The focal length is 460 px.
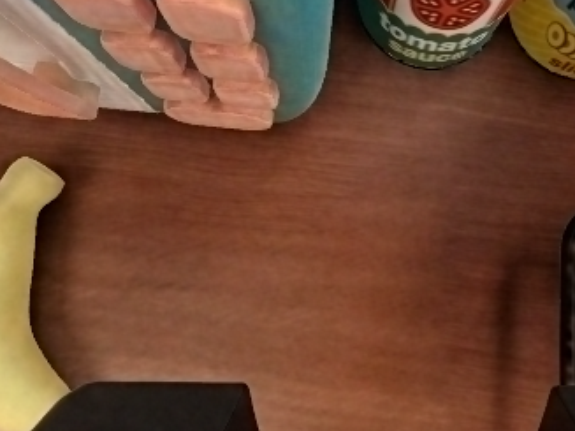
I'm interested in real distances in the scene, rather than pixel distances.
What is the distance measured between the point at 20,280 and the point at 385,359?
13.2cm

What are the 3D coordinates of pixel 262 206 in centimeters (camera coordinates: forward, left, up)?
(18.9, 0.6, 0.3)

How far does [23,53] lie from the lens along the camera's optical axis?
161mm

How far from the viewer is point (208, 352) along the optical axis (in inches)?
7.30

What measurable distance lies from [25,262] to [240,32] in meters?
0.12

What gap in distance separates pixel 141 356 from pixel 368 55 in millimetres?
150

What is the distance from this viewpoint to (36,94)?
0.456 ft

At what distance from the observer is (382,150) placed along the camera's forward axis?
0.19 meters

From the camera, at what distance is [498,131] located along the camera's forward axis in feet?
0.60

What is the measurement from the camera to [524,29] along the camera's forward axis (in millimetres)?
175

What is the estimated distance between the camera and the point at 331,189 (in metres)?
0.19

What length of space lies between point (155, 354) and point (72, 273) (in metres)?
0.04

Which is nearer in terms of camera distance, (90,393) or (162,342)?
(90,393)

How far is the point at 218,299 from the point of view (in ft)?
0.61

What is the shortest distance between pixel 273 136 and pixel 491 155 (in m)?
0.09

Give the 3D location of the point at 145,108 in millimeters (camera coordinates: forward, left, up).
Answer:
(183, 48, 39)

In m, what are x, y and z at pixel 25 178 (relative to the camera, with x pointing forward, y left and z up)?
(0.178, 0.085, 0.013)

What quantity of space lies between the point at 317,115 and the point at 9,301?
0.13 metres

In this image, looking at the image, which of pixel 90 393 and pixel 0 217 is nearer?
pixel 90 393

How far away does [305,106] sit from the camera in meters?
0.16
